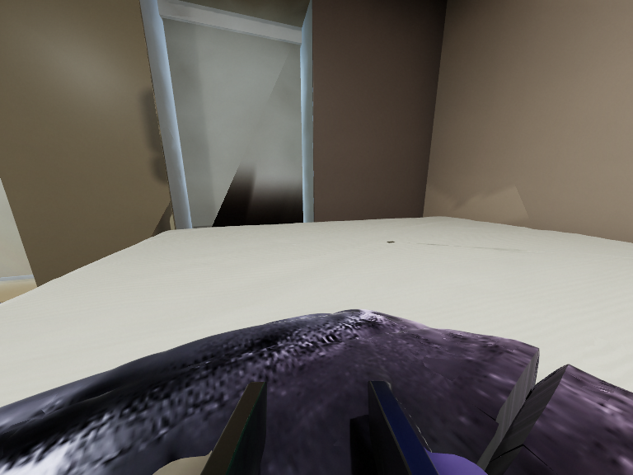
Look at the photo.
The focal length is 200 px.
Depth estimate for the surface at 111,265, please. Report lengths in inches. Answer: Somewhere near 21.4 in.
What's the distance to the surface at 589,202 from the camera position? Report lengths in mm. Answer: The camera is 985 mm from the surface at 589,202.
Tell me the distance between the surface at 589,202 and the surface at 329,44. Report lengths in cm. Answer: Around 173.5 cm, point to point.
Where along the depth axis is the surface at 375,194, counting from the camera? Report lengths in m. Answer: 1.753 m or so.
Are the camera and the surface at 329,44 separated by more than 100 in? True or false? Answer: False.
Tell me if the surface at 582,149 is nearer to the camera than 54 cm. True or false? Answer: False.
